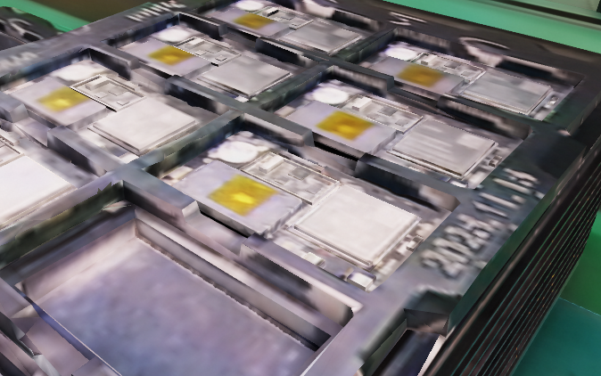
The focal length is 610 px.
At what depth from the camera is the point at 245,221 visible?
0.869ft

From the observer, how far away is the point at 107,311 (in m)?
0.25

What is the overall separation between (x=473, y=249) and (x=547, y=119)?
4.90 inches

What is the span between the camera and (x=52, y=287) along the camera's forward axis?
0.26m

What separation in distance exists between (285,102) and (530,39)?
0.616 ft

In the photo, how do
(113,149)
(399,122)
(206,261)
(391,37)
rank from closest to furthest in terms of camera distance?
(206,261)
(113,149)
(399,122)
(391,37)

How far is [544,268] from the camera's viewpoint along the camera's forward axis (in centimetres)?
33.0

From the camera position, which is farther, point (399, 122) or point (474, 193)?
point (399, 122)

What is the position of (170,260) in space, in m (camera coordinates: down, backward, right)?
(0.033, -0.277, -0.059)

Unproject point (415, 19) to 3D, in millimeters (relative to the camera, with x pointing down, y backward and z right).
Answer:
(-127, -460, 86)

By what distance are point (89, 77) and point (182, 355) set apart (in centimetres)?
22.1

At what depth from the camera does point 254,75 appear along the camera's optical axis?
390 millimetres

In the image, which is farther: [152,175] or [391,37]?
[391,37]

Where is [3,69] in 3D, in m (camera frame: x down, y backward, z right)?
(-0.073, -0.373, -0.183)

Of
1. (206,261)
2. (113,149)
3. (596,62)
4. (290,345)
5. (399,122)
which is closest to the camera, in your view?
(290,345)

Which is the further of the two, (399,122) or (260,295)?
(399,122)

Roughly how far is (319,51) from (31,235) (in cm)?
24.3

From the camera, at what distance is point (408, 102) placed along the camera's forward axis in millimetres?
369

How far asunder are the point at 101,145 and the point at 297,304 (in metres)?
0.15

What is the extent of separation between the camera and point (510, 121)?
33.6 centimetres

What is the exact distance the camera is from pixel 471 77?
39.8 cm

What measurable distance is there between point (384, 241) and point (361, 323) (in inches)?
2.03

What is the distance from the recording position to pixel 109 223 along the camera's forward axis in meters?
0.28
